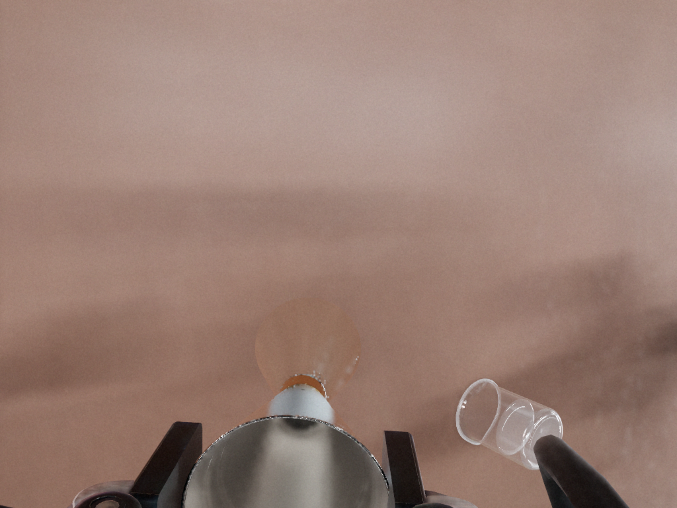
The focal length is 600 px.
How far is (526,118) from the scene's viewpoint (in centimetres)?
44.0

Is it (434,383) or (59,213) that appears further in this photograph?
(434,383)

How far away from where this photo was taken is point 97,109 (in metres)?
0.271

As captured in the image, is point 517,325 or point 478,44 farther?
point 517,325

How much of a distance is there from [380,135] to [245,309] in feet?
0.434

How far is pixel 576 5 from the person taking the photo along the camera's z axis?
45.3 centimetres

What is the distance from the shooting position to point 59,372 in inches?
10.97

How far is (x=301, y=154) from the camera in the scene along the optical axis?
0.336 meters

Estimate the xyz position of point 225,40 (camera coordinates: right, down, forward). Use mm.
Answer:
(-56, -106, 301)

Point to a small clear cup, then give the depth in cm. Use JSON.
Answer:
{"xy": [493, 404], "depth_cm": 42.6}

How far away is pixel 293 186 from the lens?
13.21 inches

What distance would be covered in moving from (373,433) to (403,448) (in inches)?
10.48

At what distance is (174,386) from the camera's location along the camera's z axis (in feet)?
1.026

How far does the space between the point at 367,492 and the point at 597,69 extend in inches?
17.25

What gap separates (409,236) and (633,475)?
1.367 ft

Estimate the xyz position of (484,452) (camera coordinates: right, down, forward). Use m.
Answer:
(0.114, 0.154, 0.470)

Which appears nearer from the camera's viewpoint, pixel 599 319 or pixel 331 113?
pixel 331 113

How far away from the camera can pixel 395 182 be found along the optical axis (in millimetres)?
378
